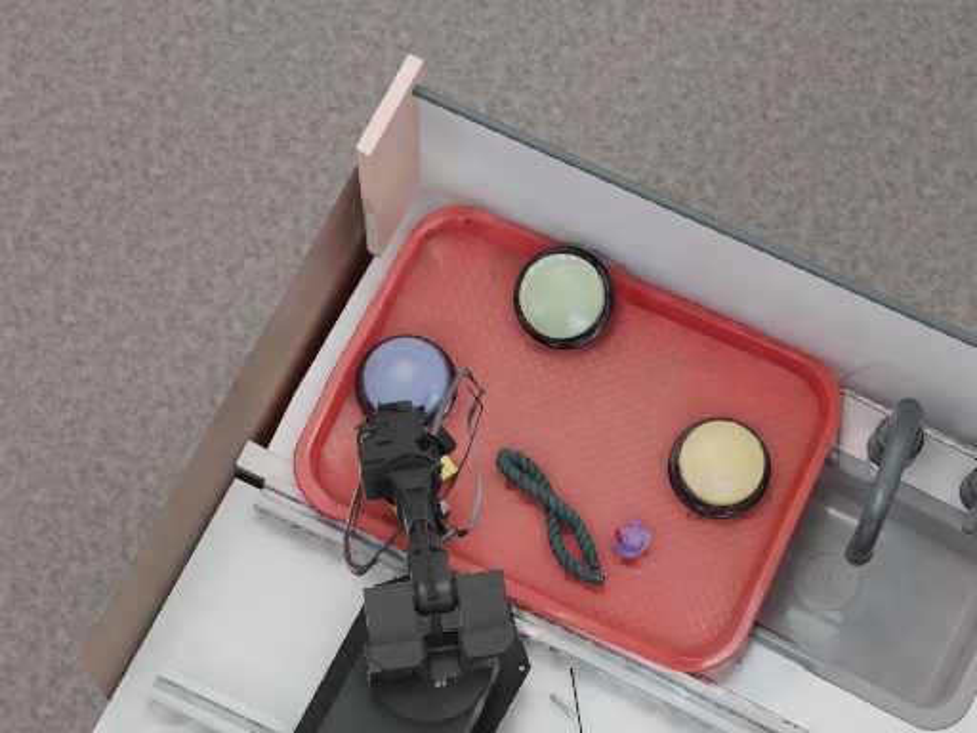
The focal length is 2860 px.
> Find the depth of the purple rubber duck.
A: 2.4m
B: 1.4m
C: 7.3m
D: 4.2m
A
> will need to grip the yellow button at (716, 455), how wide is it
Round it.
0.1m
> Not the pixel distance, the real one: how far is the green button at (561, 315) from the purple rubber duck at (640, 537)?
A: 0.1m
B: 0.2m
B
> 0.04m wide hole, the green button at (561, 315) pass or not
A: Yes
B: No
B
